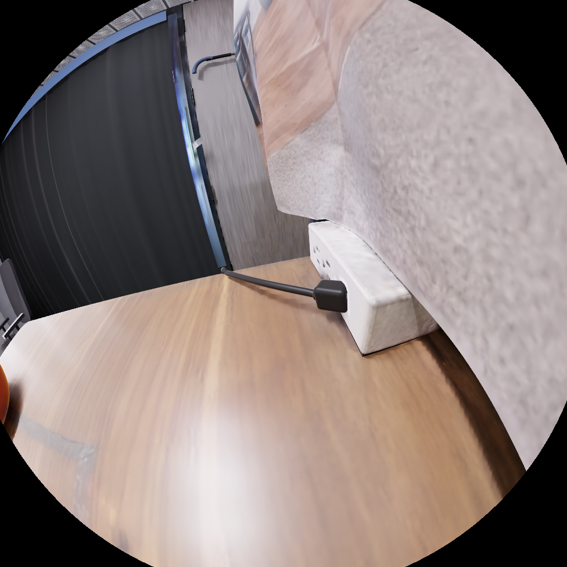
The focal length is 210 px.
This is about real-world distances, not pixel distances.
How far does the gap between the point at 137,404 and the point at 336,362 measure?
14.4 cm

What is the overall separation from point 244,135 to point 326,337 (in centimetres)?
131.5

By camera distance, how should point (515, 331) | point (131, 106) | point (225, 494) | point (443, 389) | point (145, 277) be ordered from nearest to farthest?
point (515, 331) < point (225, 494) < point (443, 389) < point (131, 106) < point (145, 277)

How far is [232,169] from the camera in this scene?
1155 millimetres

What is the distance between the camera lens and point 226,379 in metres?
0.13

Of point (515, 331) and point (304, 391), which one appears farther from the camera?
point (304, 391)

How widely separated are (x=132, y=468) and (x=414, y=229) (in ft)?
0.67

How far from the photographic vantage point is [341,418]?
0.10 metres

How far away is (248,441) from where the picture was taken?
0.09m

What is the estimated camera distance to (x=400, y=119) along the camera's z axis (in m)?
0.07

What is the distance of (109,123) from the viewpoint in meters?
0.76

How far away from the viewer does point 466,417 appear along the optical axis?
0.07m

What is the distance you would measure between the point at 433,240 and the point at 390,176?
43 mm

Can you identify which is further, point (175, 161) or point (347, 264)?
point (175, 161)

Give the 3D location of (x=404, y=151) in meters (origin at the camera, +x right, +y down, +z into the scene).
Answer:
(0.056, -0.060, 0.075)

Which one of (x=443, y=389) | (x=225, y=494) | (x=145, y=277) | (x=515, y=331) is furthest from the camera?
(x=145, y=277)

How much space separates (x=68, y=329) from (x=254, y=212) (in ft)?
4.10

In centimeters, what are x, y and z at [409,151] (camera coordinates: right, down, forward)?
(5.7, -5.9, 7.2)

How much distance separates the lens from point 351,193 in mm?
167

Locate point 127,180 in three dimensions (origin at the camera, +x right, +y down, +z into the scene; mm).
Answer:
(-977, -650, 984)

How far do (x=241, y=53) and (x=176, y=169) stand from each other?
100.8 cm

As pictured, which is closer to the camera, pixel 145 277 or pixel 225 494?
pixel 225 494

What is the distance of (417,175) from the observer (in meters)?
0.07
